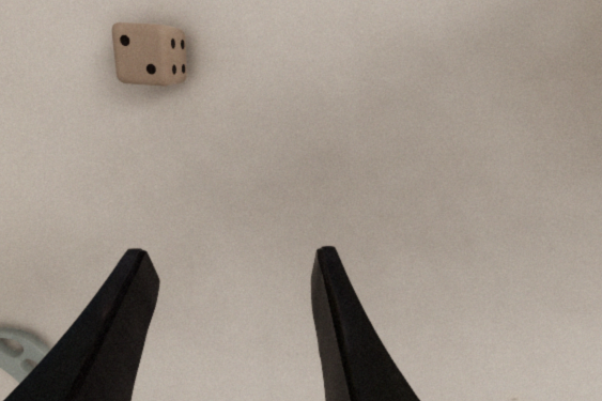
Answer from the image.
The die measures 0.037 m across.
